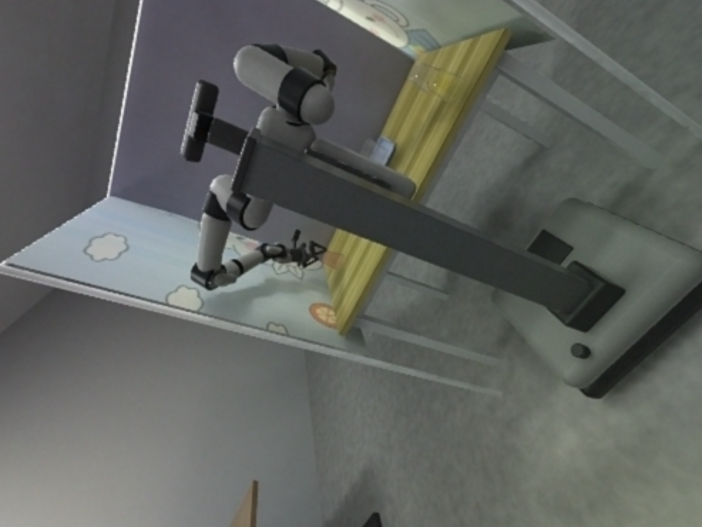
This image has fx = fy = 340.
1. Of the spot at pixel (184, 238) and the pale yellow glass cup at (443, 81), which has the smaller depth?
The pale yellow glass cup at (443, 81)
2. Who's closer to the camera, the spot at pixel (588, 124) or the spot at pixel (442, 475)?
The spot at pixel (588, 124)
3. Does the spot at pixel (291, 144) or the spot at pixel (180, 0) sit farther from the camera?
The spot at pixel (180, 0)
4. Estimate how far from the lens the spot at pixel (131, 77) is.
119.2 centimeters
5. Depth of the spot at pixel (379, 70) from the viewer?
138.1 centimeters
